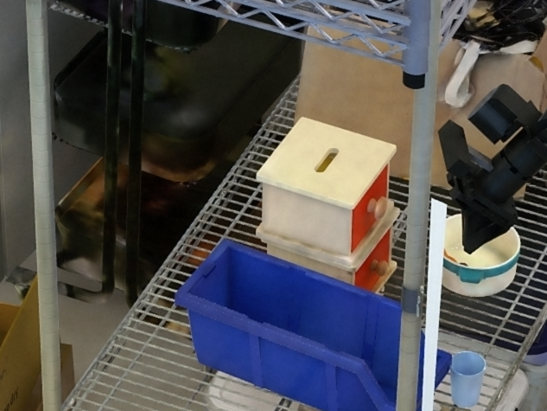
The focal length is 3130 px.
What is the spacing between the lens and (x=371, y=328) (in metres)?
4.30

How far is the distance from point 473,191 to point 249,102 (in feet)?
3.53

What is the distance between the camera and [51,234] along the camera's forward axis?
4.01 m

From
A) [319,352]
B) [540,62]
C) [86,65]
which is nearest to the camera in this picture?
[319,352]

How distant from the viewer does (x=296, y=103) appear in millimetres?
4708

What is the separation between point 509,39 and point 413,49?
3.512 feet

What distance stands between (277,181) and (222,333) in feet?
0.74

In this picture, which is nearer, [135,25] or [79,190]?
[135,25]

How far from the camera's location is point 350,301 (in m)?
4.30

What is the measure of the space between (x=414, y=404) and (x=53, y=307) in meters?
0.50

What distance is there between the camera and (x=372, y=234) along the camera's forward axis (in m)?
4.41

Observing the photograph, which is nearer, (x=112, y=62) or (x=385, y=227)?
(x=385, y=227)

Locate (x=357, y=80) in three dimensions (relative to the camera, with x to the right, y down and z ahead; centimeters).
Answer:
(12.5, -18.7, 467.2)

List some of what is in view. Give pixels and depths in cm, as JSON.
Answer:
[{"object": "blue container", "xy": [293, 314], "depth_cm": 435.9}, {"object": "blue cup", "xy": [472, 373], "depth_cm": 431.2}, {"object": "wooden coin box", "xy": [342, 208], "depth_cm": 431.1}]

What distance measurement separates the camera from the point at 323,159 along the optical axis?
14.355ft

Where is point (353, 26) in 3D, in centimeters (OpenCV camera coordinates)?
(9.2, -20.4, 357.3)

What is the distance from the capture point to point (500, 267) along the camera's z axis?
14.592 feet

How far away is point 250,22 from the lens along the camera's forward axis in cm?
363.9
